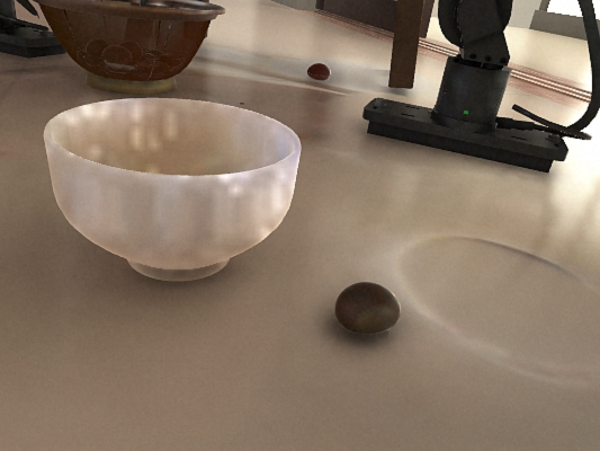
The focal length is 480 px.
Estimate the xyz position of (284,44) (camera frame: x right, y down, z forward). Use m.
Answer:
(-0.033, -0.383, 1.016)

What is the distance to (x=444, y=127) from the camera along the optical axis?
0.470 metres

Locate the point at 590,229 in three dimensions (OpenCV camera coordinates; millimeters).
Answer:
(214, 3, 350)

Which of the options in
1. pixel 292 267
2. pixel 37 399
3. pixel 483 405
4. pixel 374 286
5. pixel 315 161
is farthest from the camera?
pixel 315 161

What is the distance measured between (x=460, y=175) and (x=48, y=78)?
0.451 m

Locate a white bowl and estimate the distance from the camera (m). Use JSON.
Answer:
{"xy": [182, 183], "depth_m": 0.176}

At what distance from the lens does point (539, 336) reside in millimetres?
229

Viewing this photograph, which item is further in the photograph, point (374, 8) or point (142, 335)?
point (374, 8)

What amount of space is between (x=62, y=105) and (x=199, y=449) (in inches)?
15.78

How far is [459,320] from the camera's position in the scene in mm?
232

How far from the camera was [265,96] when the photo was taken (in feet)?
1.925

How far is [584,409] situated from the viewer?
19.0cm

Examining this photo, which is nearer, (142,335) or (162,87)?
(142,335)

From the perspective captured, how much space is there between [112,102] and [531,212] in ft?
0.994

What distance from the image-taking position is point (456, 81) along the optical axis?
457 millimetres

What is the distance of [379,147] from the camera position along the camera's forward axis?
1.520ft

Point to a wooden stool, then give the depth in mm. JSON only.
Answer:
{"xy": [397, 78], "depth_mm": 698}

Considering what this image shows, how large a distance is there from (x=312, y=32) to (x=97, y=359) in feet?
4.147

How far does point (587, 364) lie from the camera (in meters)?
0.215
